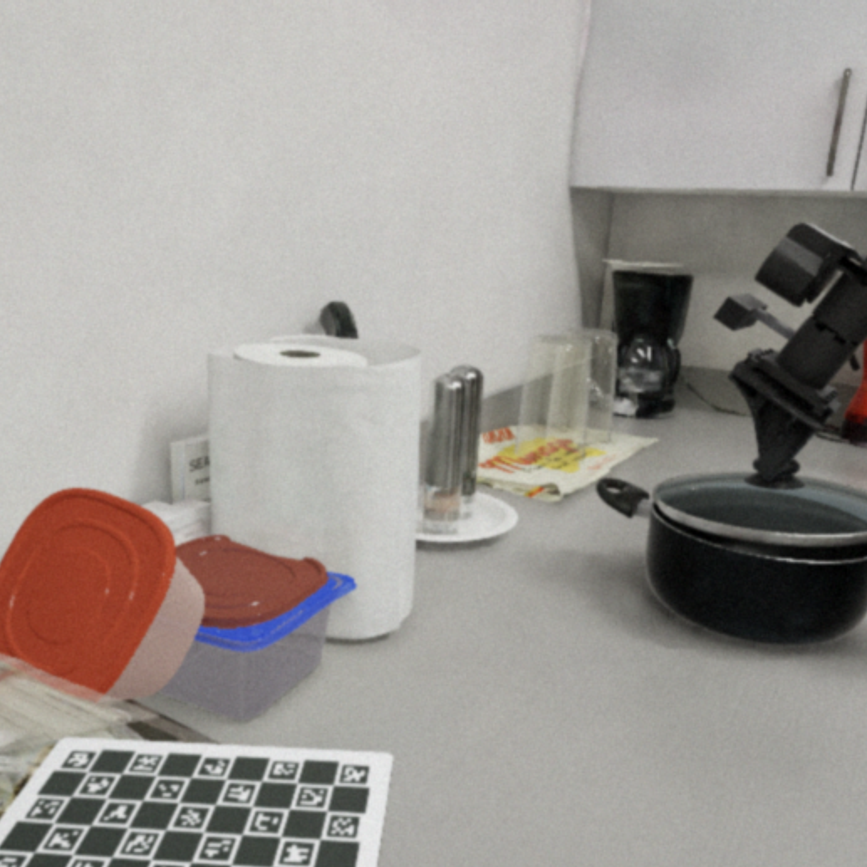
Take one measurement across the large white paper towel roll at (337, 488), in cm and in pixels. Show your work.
Real span: about 21.2 cm
Opposite edges: (210, 488), (417, 488)
Span in the image = 417 - 210 = 207 px
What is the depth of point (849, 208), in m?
1.786
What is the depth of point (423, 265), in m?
1.299
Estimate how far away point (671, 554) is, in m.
0.906
